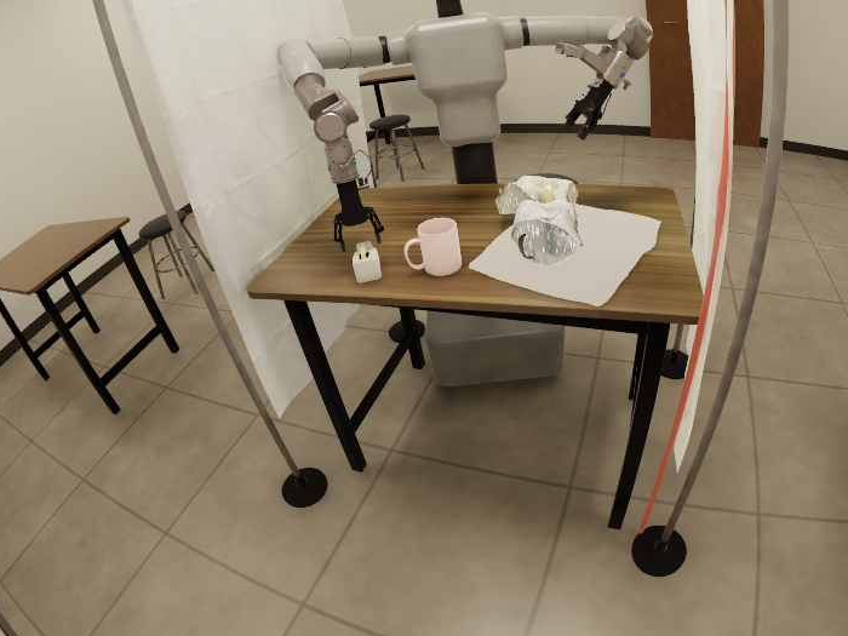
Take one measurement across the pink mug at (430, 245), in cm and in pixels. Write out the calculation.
Physical span ≈ 11.8 cm
Opposite edges: (427, 220), (435, 274)
Span in pixels = sqrt((435 - 427)^2 + (274 - 220)^2) = 55 px
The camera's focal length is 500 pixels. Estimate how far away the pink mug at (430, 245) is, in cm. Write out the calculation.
Depth = focal length * physical span / span in pixels = 500 * 11.8 / 55 = 107.3 cm
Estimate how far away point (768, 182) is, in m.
0.531
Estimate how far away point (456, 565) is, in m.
1.257
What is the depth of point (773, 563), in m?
0.990
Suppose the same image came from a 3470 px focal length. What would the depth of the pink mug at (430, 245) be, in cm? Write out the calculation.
Depth = focal length * physical span / span in pixels = 3470 * 11.8 / 55 = 744.5 cm
